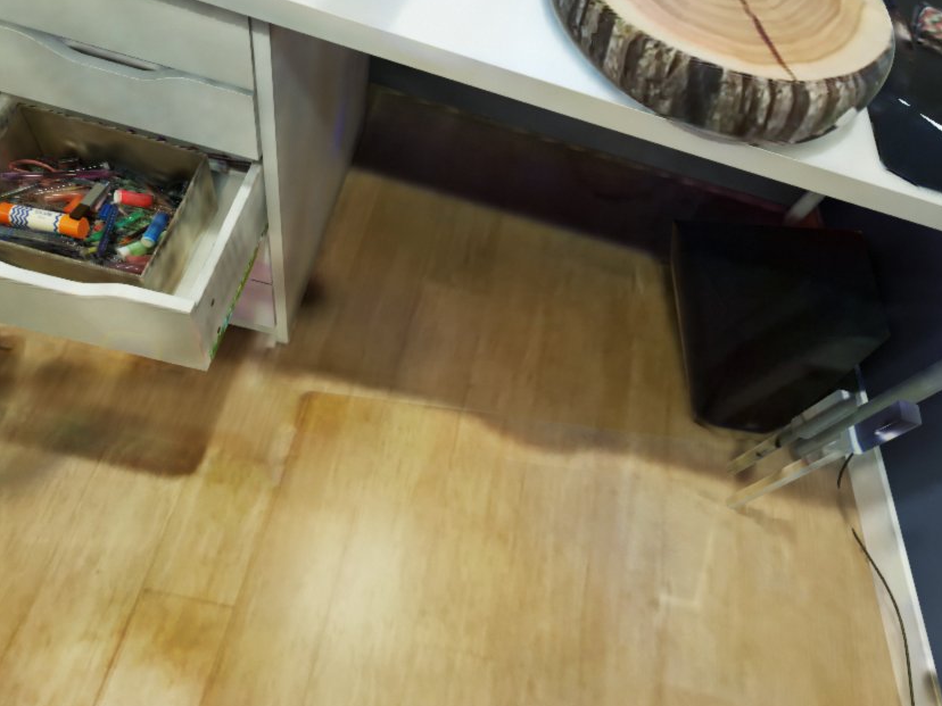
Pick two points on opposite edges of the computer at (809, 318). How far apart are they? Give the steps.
Actual span ≈ 40.8 cm
Endpoints: (680, 336), (882, 308)
Span in the image = √((882 − 680)² + (336 − 308)²) = 204 px
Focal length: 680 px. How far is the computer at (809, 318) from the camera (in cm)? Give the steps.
Depth = focal length × actual span ÷ span in the image = 680 × 40.8 ÷ 204 = 136.0 cm
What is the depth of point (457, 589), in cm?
111.6
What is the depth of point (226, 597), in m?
1.034
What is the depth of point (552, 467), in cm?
125.7
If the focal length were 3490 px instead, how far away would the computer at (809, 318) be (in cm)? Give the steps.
Depth = focal length × actual span ÷ span in the image = 3490 × 40.8 ÷ 204 = 698.0 cm
